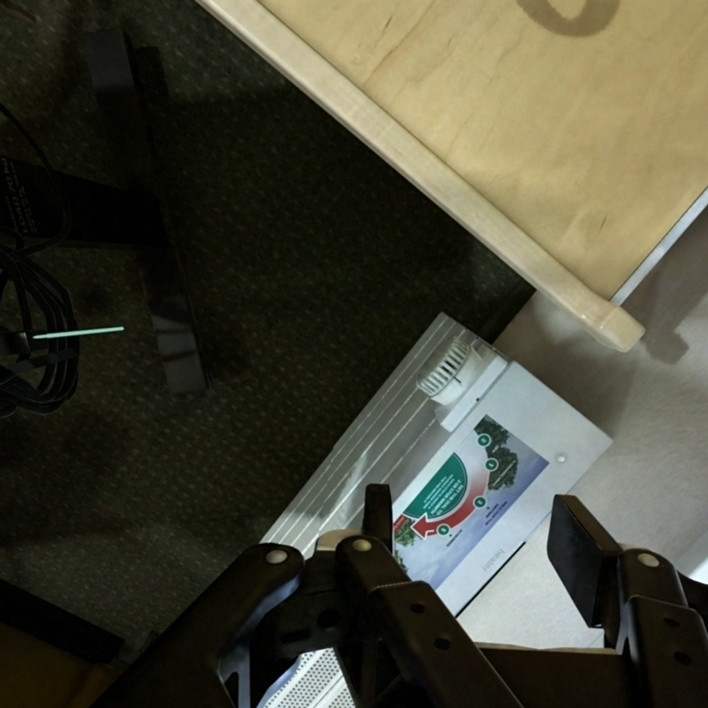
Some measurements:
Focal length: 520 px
how much further forward from fingertips to the spot at <702, 413>
[1] 22.1 cm
[2] 39.0 cm

[1] 22.1 cm

Measured only along the gripper's pointing direction, how far away from the fingertips is the spot at <673, 522>?
[1] 27.1 cm
[2] 43.5 cm
[3] 16.9 cm
[4] 10.6 cm

[3] 16.9 cm

Question for the scene: gripper goes 45 cm ahead in its facing direction — is the spot at <41, 301> still beyond it?
[1] Yes
[2] No

[2] No

Operator question: is the spot at <673, 522> to the gripper's left in this view?
[1] Yes
[2] No

[2] No

up or down, gripper frame, gripper line to the spot at <41, 301>, how far
[1] up by 5.2 cm
[2] down by 5.2 cm

[1] up by 5.2 cm

hmm, the spot at <702, 413>... left of my hand or right?
[1] right
[2] left

[1] right

